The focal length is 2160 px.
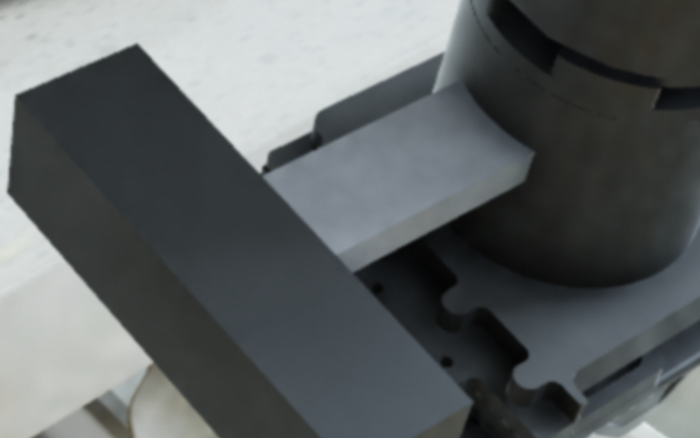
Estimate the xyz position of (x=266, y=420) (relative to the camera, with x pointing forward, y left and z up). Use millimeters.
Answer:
(341, 13, -32)

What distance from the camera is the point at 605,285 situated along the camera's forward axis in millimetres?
401

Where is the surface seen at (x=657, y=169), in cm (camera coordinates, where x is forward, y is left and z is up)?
(37.7, -5.4, 0.9)

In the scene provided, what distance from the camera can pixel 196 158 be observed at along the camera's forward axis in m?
0.362

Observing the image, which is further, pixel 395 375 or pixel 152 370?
pixel 152 370

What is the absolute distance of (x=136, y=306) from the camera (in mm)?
361

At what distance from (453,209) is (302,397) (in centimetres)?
5.4

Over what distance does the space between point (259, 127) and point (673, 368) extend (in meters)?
0.133

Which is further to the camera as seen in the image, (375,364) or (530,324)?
(530,324)

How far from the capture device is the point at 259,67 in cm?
53.4

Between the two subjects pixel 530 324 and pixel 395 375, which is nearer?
pixel 395 375

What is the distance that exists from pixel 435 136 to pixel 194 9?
0.205 m

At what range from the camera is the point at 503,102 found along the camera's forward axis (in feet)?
1.234

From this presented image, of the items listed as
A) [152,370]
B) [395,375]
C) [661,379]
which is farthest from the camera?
[152,370]

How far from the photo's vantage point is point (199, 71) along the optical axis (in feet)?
1.774

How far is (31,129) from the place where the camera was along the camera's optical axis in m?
0.364

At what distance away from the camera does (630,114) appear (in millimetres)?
365

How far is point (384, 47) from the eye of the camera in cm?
52.5

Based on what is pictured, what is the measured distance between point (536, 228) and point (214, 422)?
0.073 meters

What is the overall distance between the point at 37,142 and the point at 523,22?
3.36 inches

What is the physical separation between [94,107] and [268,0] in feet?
0.659

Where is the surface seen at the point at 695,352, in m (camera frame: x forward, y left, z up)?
(0.426, -0.069, -0.026)

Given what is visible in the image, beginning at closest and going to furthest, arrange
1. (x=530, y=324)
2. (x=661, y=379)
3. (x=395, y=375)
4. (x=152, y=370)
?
(x=395, y=375) → (x=530, y=324) → (x=661, y=379) → (x=152, y=370)
